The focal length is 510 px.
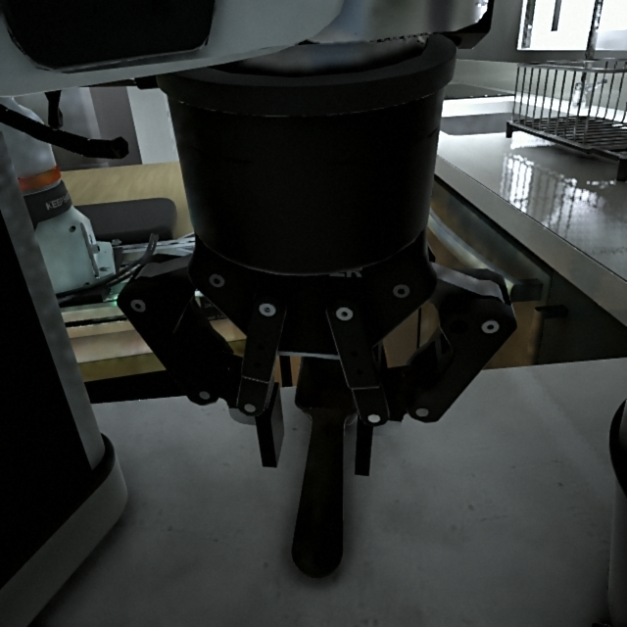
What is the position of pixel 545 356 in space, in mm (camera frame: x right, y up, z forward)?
(305, -56, 668)

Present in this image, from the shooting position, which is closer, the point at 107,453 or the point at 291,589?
the point at 291,589

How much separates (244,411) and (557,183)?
749 mm

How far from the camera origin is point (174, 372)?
0.198 m

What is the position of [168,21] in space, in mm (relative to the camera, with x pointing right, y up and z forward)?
(-22, 45, 78)

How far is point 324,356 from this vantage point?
187 millimetres

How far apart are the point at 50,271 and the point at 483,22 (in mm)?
634

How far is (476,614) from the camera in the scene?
0.209m

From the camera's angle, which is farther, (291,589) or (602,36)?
(602,36)

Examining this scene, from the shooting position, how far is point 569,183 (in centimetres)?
78.4

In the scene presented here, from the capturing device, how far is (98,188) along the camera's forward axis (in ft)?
4.603

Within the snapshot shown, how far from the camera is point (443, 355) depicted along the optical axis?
0.186m

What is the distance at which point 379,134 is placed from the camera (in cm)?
11.4

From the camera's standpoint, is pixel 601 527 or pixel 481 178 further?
pixel 481 178

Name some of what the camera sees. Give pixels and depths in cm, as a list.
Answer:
- black scoop [312, 539]: 24.0 cm
- dish rack [578, 130]: 101.8 cm

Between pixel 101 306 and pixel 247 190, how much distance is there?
2.008ft

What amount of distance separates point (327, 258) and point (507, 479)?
0.202m

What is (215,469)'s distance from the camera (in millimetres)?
289
